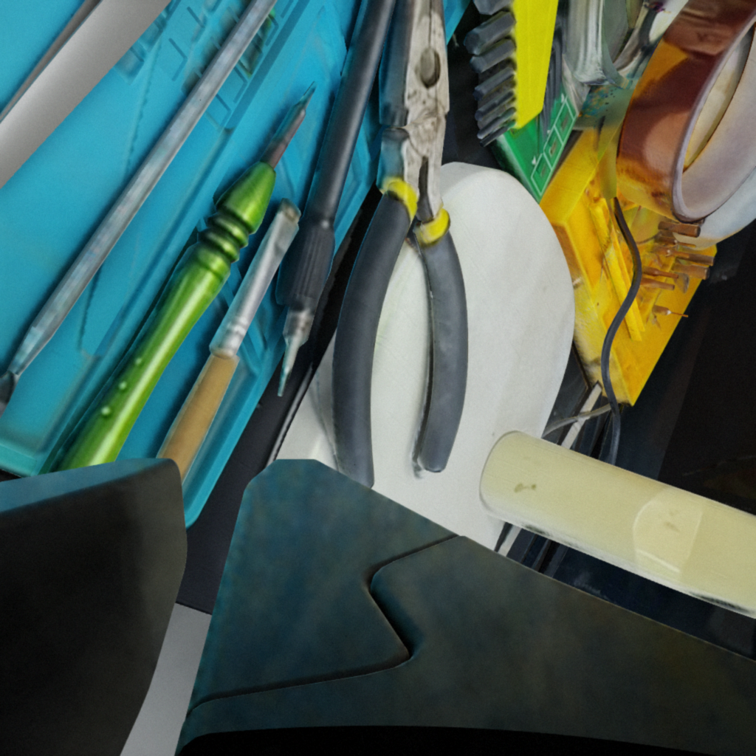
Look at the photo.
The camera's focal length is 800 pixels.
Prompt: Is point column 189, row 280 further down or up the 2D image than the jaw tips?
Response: Up

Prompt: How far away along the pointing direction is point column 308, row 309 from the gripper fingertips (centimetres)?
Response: 13.0cm

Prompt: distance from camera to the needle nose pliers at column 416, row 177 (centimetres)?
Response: 21.5cm

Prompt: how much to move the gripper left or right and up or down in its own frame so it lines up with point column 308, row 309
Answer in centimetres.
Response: 0.4cm left; 1.8cm down

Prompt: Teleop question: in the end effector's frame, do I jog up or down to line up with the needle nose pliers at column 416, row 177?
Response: Up

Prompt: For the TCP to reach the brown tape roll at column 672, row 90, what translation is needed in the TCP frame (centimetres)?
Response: 10.7cm right; 3.3cm up; 20.8cm forward

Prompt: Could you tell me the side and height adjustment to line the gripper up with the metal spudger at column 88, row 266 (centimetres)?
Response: 4.2cm left; 0.2cm up

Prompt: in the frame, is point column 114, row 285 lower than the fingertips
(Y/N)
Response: N

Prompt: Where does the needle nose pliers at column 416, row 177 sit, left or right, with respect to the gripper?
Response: Right

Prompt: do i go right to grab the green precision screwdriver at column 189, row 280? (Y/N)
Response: N

